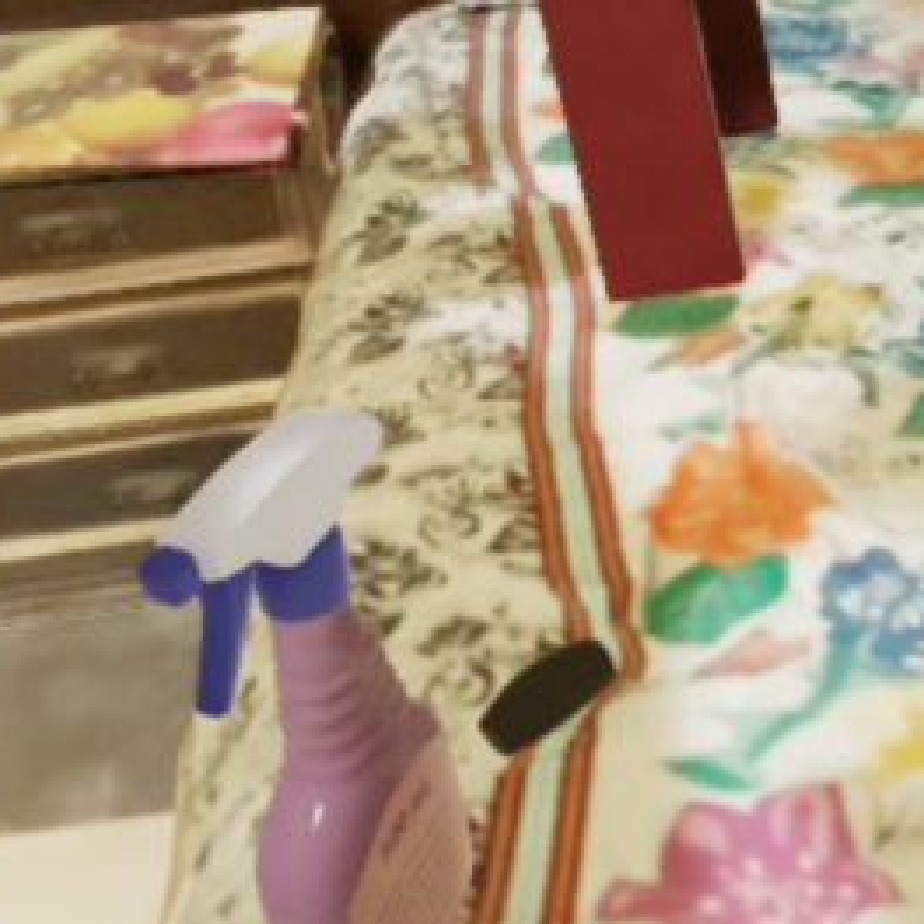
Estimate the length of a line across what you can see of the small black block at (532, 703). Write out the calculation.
Actual size ≈ 7.0 cm
Opposite edges: (486, 739), (608, 647)
Apparent size = √((608 - 486)² + (739 - 647)²) = 153 px
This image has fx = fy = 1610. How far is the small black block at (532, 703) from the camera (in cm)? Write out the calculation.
Distance from the camera = focal length · actual size / apparent size = 1610 · 7.0 / 153 = 73.7 cm
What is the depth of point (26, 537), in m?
1.498
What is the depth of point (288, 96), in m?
1.317
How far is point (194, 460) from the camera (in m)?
1.468
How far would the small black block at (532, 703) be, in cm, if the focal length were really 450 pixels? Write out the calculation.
Distance from the camera = focal length · actual size / apparent size = 450 · 7.0 / 153 = 20.6 cm
